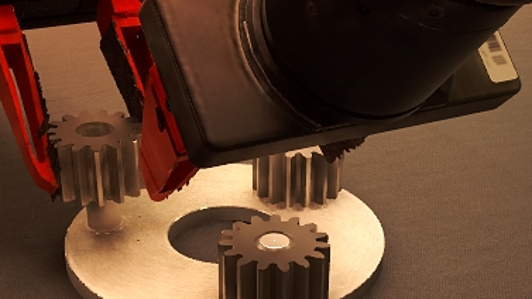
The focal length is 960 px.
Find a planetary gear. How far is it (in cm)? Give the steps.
Pixel: (301, 270)
Endpoints: (218, 271), (330, 271)
Apparent size = 330 - 218 = 112 px
Real size ≈ 4.2 cm
Distance = focal length × real size / apparent size = 960 × 4.2 / 112 = 36.0 cm
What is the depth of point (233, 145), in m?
0.250
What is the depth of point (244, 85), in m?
0.257
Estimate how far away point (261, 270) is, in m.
0.341
